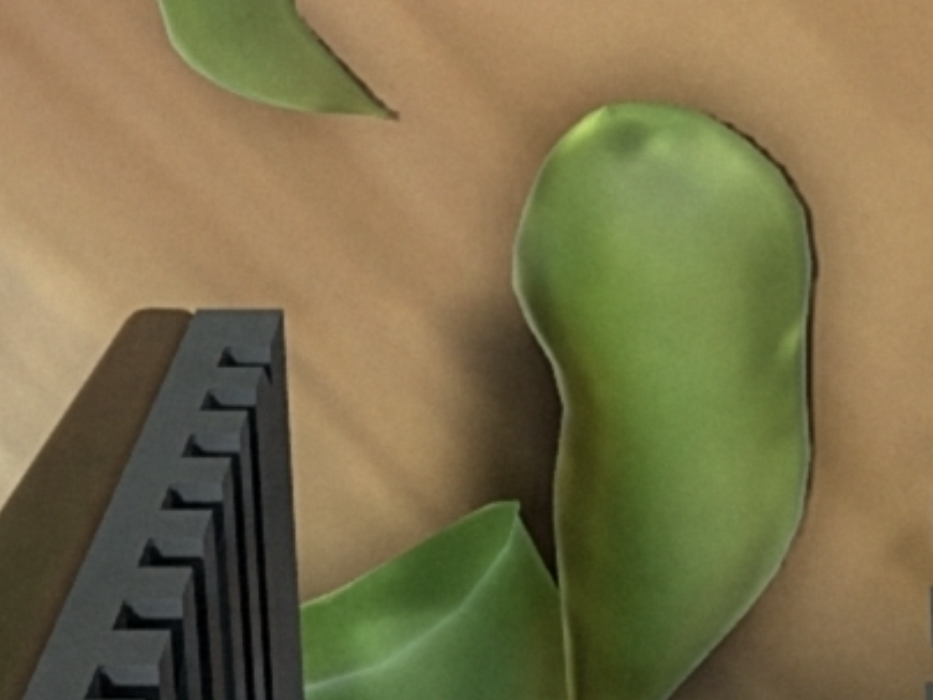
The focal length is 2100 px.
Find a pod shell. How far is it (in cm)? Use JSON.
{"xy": [693, 370], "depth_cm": 13.3}
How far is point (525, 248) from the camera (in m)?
0.134
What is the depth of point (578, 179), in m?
0.130
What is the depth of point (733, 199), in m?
0.131
